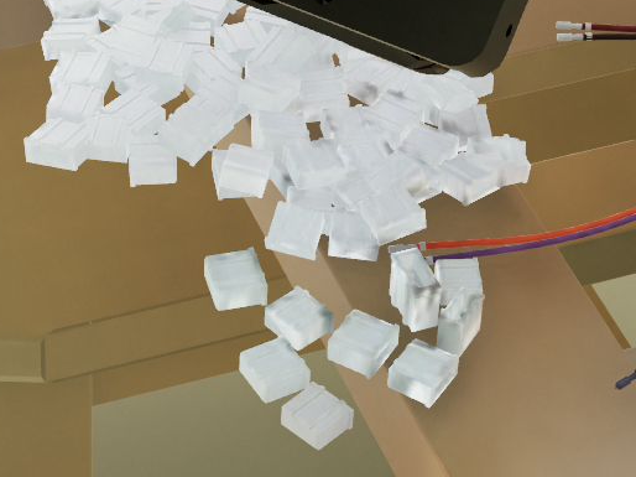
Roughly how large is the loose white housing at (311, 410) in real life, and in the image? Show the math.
Physical span ≈ 1.1 cm
Endpoints: (293, 398), (341, 432)
Span in pixels = √((341 − 293)² + (432 − 398)²) = 59 px
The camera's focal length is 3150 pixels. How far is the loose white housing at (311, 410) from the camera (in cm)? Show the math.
Depth = focal length × physical span / span in pixels = 3150 × 1.1 / 59 = 58.7 cm
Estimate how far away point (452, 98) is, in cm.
62.3
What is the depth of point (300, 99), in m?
0.628
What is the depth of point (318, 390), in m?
0.568
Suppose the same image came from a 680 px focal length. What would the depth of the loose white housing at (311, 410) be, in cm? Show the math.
Depth = focal length × physical span / span in pixels = 680 × 1.1 / 59 = 12.7 cm
